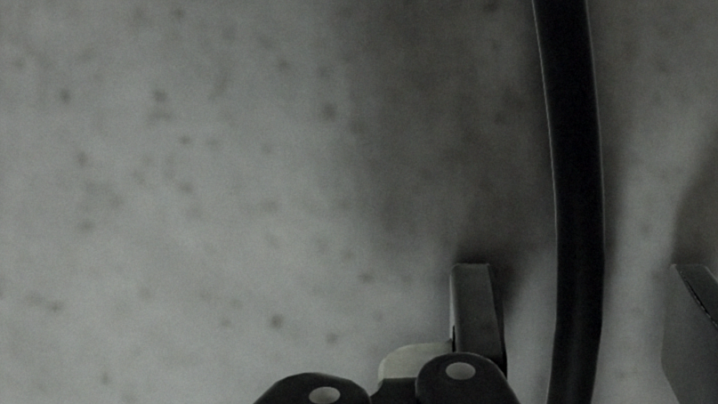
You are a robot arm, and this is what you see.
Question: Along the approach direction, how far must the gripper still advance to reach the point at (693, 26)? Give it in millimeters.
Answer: 8 millimeters

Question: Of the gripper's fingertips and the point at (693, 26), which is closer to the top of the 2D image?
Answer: The point at (693, 26)

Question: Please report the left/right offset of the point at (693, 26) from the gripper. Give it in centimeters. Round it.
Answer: Right 2 centimeters

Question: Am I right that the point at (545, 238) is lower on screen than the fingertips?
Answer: No

